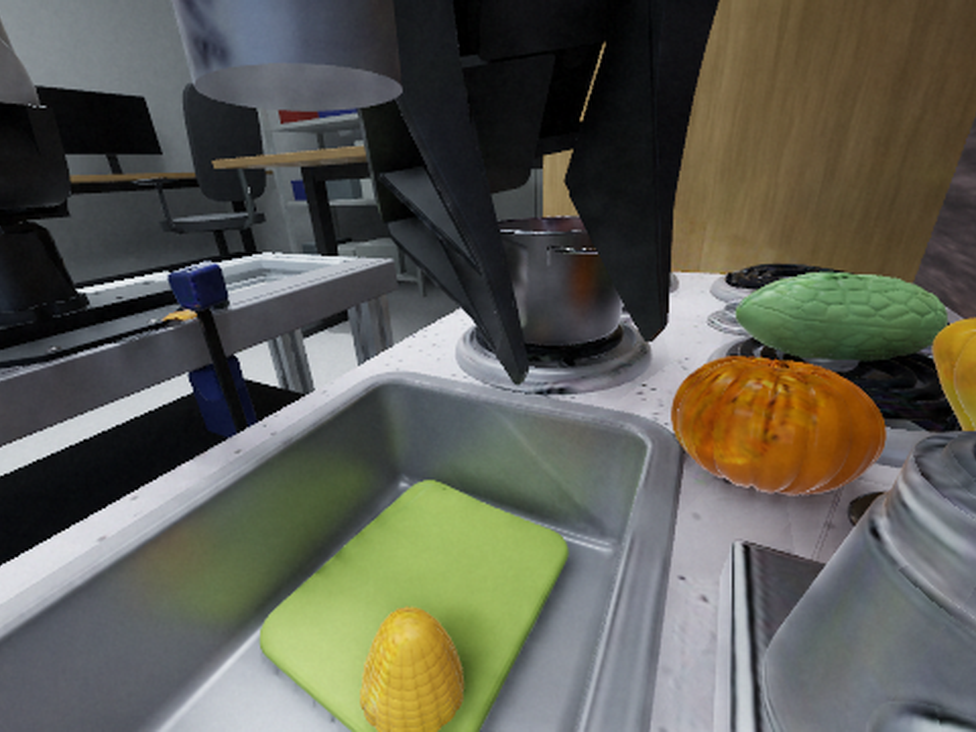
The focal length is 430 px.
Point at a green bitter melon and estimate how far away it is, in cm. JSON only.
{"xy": [893, 310], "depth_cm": 19.6}
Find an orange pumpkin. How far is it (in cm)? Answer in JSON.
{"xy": [820, 440], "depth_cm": 13.2}
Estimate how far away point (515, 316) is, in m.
0.120
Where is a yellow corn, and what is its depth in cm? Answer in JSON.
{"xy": [405, 696], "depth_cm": 14.1}
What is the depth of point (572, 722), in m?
0.152
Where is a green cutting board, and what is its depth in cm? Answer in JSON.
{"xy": [462, 574], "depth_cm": 20.5}
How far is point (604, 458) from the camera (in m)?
0.213
